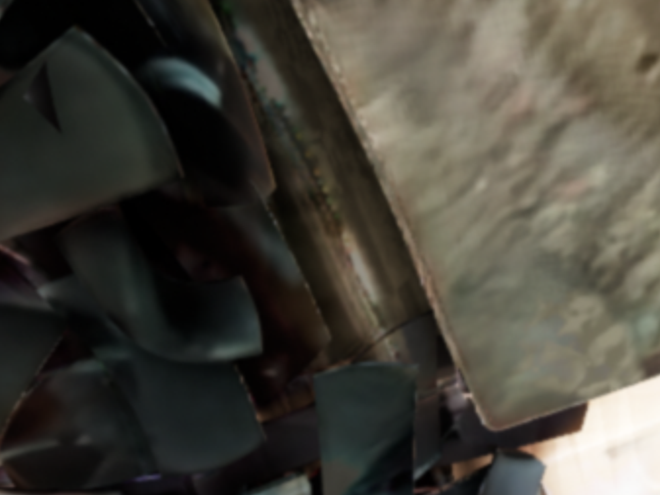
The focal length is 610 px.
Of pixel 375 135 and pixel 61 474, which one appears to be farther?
pixel 61 474

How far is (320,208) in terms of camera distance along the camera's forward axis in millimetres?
108

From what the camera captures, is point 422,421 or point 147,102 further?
point 422,421

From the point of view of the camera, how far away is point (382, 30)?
8.2cm

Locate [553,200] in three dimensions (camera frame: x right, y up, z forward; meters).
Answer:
(0.034, 0.007, 0.090)

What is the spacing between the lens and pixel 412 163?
8.8 centimetres

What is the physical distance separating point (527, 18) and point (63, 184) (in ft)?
0.212

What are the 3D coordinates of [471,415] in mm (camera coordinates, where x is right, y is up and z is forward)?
(33, -39, 135)

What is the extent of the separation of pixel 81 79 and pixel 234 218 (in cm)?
2.8

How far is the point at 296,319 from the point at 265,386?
0.049 ft

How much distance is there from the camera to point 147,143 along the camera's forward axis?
7.5cm

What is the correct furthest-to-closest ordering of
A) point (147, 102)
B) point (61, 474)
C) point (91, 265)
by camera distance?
1. point (61, 474)
2. point (91, 265)
3. point (147, 102)

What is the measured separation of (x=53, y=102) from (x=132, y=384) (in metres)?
0.050

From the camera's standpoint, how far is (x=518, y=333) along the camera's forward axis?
0.099 m

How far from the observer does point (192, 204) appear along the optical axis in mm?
92

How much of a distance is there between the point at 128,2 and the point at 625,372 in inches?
3.69

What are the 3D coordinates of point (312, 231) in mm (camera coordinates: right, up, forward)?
(-3, 2, 110)

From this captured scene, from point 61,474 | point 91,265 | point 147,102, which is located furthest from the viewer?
point 61,474

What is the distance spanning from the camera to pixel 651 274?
9.5cm

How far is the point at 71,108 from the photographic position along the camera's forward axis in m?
0.079

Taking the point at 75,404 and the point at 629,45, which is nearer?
the point at 629,45

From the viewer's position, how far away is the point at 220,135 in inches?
3.41
